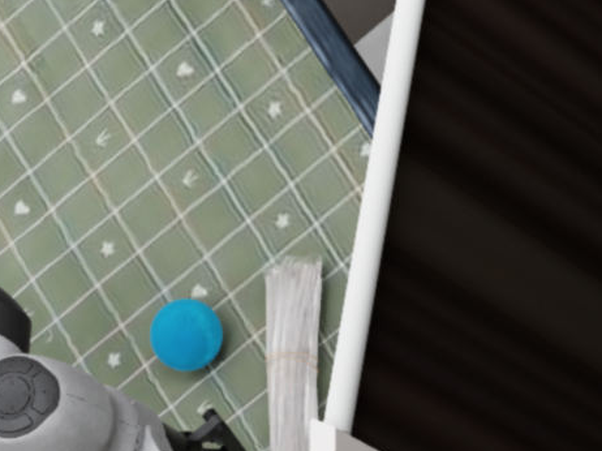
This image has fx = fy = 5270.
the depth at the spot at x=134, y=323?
About 469 cm.
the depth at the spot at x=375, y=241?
About 329 cm.
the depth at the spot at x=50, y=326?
About 473 cm.
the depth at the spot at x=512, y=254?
About 349 cm.
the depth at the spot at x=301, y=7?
About 471 cm.
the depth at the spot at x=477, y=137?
About 344 cm.
